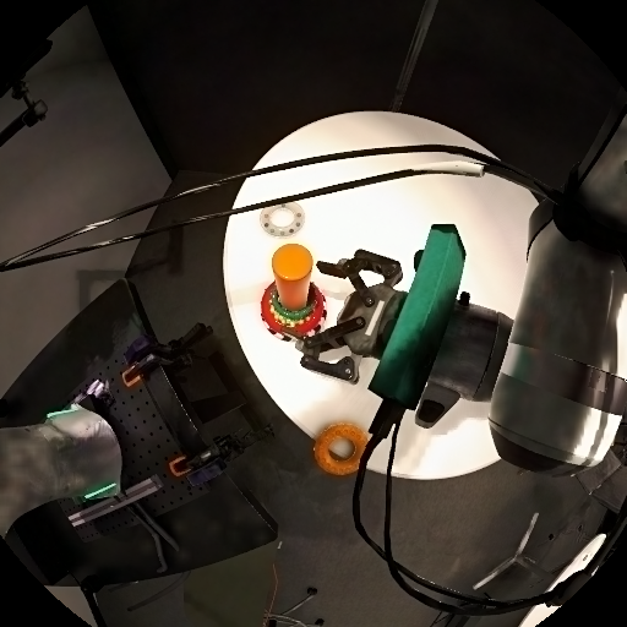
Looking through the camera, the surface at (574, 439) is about 70 mm away.
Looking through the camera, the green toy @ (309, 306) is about 348 mm away.
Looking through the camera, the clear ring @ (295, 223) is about 446 mm away.
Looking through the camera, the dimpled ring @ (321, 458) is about 364 mm away.
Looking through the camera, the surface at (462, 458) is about 389 mm away.
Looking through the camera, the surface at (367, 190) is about 500 mm away.
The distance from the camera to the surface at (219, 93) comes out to 1015 mm.
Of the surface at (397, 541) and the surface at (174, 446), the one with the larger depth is the surface at (397, 541).
